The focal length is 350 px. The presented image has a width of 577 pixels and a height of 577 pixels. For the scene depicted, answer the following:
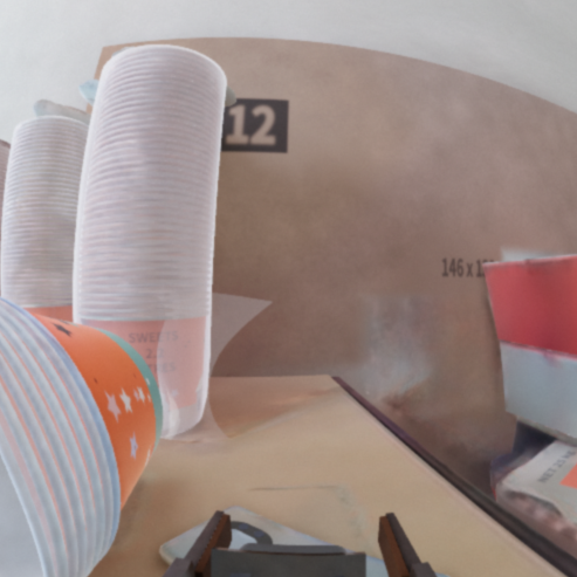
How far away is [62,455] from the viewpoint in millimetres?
100

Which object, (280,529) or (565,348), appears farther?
(565,348)

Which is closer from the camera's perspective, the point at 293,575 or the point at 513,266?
the point at 293,575

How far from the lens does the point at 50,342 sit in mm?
136

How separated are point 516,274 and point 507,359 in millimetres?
189

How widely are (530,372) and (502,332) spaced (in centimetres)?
11.3

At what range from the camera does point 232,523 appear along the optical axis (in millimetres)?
195

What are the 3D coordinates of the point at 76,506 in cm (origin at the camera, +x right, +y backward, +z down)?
(-8.1, -9.8, 8.0)

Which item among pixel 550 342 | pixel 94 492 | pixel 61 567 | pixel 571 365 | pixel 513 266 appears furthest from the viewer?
pixel 513 266

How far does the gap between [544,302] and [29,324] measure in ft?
2.282

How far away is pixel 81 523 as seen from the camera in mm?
97

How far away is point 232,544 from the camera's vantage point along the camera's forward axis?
0.565ft

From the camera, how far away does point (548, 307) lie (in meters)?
0.509

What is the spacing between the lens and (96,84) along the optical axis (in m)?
0.412

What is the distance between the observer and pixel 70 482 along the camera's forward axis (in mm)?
99

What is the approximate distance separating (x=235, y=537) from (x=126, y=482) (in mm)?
76

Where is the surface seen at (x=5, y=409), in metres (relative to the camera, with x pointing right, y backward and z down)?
(-0.092, -0.084, 0.039)

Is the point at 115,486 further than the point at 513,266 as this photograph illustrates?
No

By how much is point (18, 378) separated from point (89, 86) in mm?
483

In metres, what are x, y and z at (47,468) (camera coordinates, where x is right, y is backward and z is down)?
(-0.084, -0.091, 0.061)

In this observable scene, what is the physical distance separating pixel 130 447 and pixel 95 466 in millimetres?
54

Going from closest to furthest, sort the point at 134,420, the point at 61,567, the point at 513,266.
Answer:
the point at 61,567
the point at 134,420
the point at 513,266

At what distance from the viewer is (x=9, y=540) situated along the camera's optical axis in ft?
0.436
